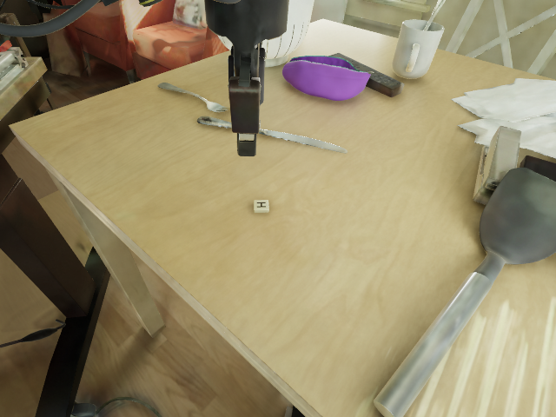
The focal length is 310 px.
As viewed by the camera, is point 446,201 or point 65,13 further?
point 446,201

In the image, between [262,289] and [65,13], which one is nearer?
[65,13]

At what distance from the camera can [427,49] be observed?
0.636 meters

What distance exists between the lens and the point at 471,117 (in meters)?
0.584

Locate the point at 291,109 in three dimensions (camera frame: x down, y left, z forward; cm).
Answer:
(-18.4, -2.5, 58.0)

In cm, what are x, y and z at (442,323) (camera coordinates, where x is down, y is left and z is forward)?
(9.8, -14.0, 26.6)

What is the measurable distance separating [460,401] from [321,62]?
0.633 meters

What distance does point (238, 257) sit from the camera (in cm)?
34.1

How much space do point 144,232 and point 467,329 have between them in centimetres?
34.8

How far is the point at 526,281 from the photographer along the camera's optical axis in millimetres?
333

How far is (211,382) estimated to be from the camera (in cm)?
94.1

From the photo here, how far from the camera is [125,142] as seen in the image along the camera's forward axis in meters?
0.484

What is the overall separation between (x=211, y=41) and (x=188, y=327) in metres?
1.230

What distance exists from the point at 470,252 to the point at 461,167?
0.170m

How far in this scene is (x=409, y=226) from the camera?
1.259ft

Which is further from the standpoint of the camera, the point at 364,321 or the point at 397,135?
the point at 397,135

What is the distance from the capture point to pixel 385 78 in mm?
644
